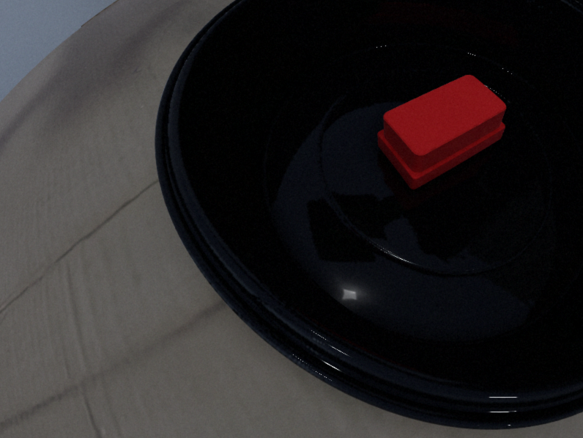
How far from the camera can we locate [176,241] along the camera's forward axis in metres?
0.094

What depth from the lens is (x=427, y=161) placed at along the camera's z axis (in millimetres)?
72

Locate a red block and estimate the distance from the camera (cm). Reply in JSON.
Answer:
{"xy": [441, 114], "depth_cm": 7.2}

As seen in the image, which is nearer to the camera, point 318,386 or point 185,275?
point 318,386

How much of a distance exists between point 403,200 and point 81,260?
119 millimetres

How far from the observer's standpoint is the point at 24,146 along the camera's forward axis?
0.168 m

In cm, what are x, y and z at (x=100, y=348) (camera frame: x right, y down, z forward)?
(-6.3, 4.5, 8.2)

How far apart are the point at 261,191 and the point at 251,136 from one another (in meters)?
0.018

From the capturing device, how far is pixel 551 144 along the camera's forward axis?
0.253 ft

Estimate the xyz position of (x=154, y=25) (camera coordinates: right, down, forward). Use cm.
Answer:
(-11.0, -16.2, 19.7)

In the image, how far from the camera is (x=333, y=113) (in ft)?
0.335

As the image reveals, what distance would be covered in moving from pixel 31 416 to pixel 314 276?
0.129 metres

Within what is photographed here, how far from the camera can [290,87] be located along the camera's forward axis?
10.9 cm

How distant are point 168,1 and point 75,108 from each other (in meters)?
0.152

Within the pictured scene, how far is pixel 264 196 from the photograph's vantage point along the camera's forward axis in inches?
3.61

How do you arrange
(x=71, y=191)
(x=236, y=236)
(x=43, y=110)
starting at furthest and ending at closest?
(x=43, y=110), (x=71, y=191), (x=236, y=236)

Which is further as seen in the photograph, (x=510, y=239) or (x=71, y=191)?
(x=71, y=191)

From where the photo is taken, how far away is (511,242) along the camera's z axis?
0.226 feet
